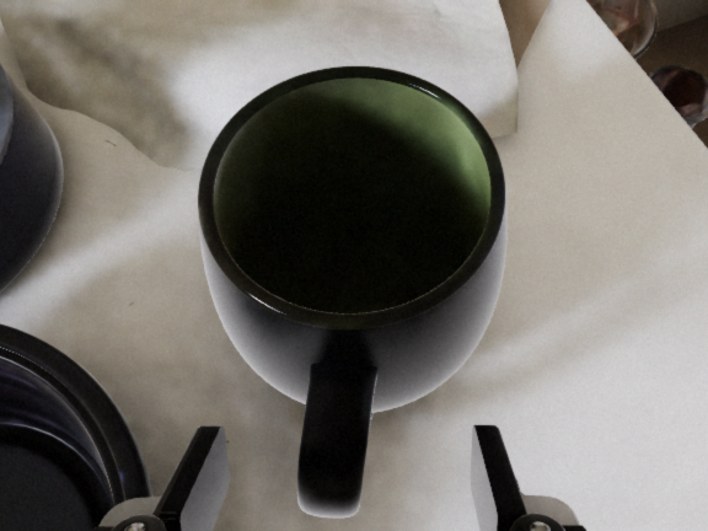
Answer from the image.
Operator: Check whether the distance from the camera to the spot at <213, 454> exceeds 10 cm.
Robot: yes
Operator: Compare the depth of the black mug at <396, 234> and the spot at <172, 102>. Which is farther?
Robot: spot at <172, 102>
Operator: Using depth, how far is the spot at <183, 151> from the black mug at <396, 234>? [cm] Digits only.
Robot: 12.4
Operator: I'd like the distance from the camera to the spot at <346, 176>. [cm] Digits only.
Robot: 25.1
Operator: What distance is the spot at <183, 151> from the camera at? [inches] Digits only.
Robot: 12.2
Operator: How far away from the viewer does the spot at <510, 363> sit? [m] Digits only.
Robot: 0.257
